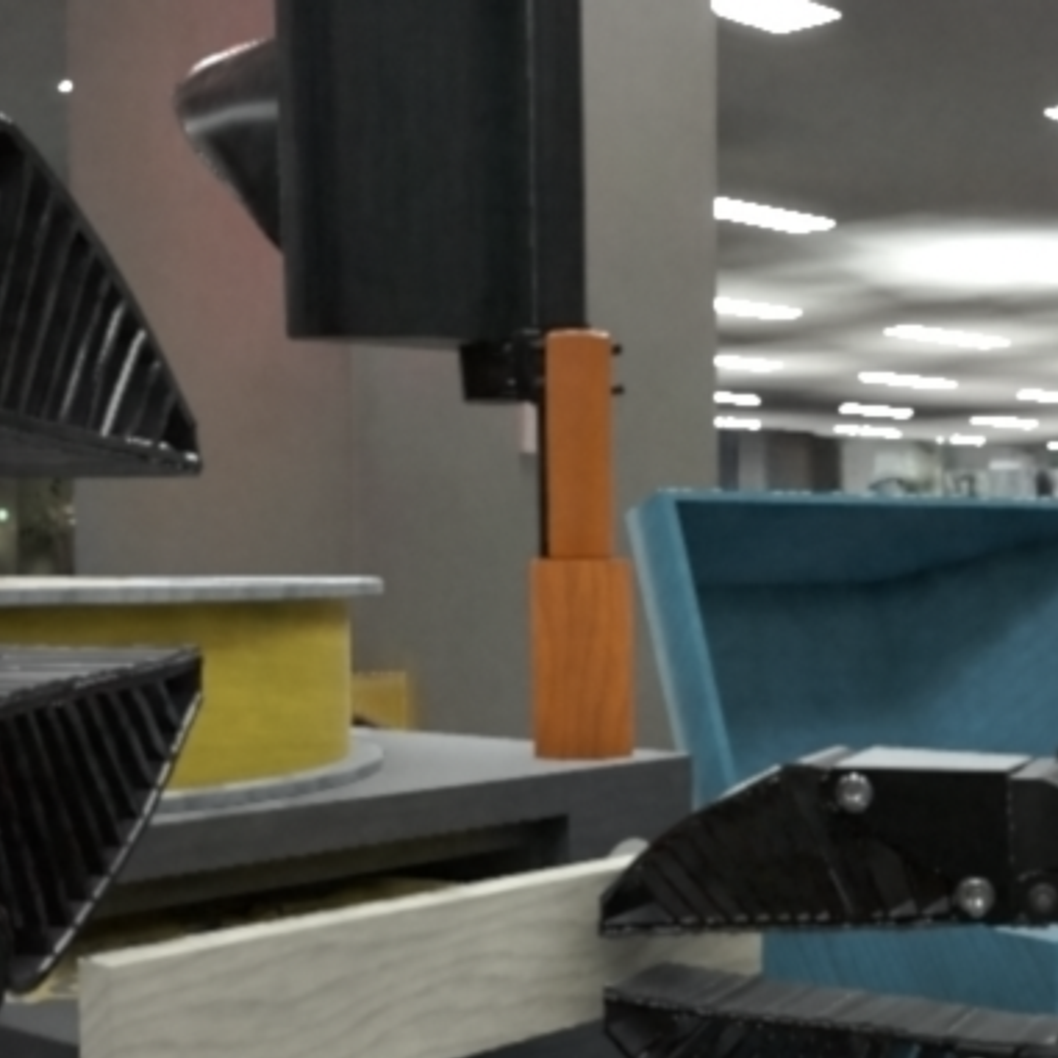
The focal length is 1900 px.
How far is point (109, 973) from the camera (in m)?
0.257
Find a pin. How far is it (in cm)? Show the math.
Position in the image: (578, 376)
Opposite edges: (577, 330), (581, 560)
Span in pixels = sqrt((581 - 577)**2 + (560 - 330)**2) = 230 px
True span ~ 5.0 cm
Distance = focal length * true span / span in pixels = 1900 * 5.0 / 230 = 41.3 cm
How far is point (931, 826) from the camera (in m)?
0.300
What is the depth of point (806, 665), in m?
0.635
